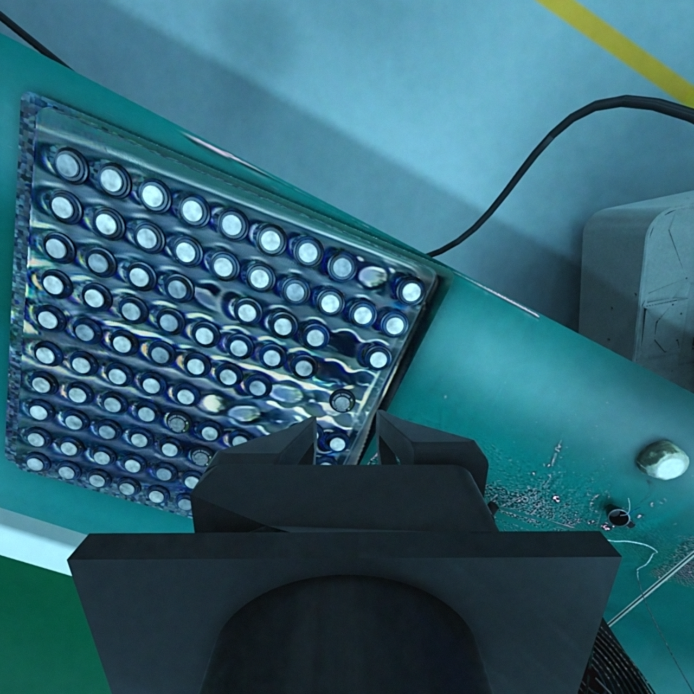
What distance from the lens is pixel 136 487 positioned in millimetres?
226

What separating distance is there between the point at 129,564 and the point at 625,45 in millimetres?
1179

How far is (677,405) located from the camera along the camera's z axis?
22.1cm

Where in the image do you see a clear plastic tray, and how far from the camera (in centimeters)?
(47, 120), 15.3 centimeters

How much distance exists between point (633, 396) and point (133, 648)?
27.6 cm

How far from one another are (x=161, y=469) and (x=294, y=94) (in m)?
0.865

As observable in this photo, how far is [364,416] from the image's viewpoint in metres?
0.208

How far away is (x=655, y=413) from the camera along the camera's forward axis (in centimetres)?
22.3

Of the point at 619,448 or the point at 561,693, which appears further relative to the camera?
the point at 619,448

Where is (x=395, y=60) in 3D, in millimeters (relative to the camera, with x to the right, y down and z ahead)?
(109, -640, 754)

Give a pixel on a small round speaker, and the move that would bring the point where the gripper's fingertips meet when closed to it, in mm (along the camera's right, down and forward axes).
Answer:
(344, 403), offset (-1, -5, 32)

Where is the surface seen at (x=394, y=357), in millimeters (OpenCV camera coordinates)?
(27, 6, 194)

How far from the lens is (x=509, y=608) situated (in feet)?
0.217

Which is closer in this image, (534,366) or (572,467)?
(534,366)

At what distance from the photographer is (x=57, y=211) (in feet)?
0.536

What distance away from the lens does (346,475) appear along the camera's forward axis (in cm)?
8.5

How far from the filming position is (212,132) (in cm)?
80.4

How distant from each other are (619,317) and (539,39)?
0.639 meters

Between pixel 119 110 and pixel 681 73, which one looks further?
pixel 681 73
